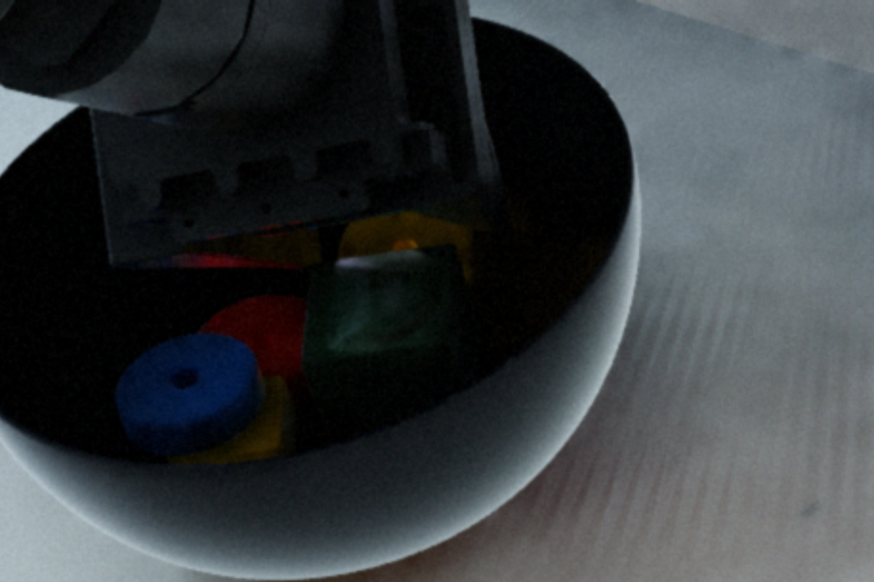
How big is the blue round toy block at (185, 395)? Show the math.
Real span ≈ 3.6 cm
Endpoints: (120, 418), (259, 371)
Span in pixels = √((259 - 120)² + (418 - 371)²) = 147 px
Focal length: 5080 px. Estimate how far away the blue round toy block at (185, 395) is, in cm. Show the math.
Distance from the camera = focal length × real span / span in pixels = 5080 × 3.6 / 147 = 124.4 cm
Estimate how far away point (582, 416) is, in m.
1.213
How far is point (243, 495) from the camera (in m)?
1.167
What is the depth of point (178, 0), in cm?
110.0
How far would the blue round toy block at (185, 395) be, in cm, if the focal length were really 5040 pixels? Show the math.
Distance from the camera = focal length × real span / span in pixels = 5040 × 3.6 / 147 = 123.4 cm
